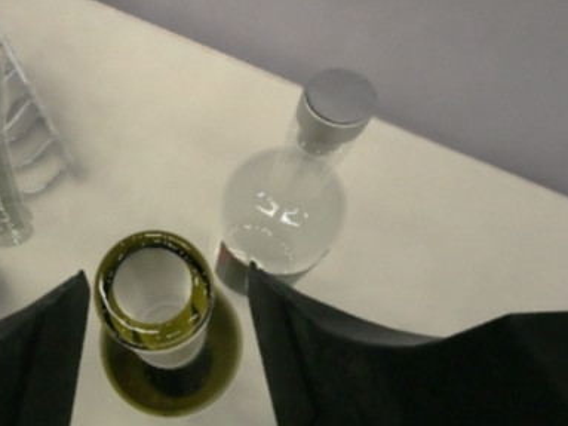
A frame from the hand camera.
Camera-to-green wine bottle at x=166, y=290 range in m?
0.120
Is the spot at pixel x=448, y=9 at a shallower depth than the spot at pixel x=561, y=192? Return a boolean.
True
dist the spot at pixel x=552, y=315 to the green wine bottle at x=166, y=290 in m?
0.103
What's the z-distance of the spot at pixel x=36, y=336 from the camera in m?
0.080
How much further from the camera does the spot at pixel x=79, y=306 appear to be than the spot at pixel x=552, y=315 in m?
0.074
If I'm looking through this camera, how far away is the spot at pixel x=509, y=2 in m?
0.395
